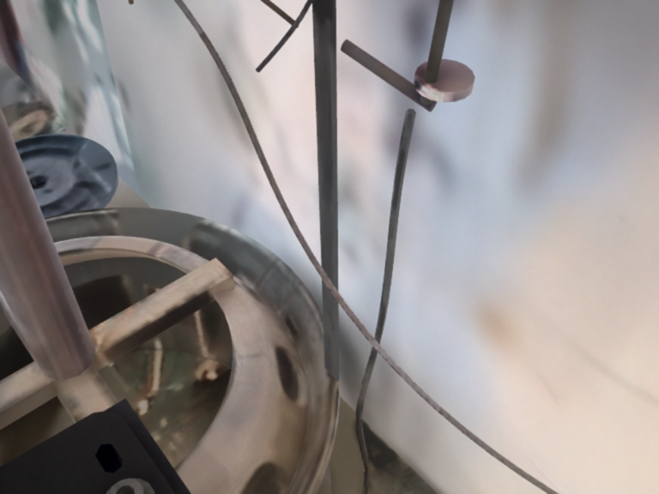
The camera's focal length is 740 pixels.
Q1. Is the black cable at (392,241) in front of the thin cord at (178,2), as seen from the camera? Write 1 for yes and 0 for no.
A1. 0

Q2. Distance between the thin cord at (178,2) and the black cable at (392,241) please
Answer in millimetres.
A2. Roughly 290 mm in a straight line.

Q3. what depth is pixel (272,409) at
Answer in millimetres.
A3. Somewhere near 867 mm.

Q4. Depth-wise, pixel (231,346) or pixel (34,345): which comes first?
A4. Pixel (34,345).

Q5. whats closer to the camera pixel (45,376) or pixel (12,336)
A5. Closer: pixel (45,376)

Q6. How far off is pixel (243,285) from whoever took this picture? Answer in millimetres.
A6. It's 1017 mm away.

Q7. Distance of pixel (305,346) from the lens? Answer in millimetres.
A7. Pixel (305,346) sits about 984 mm away.

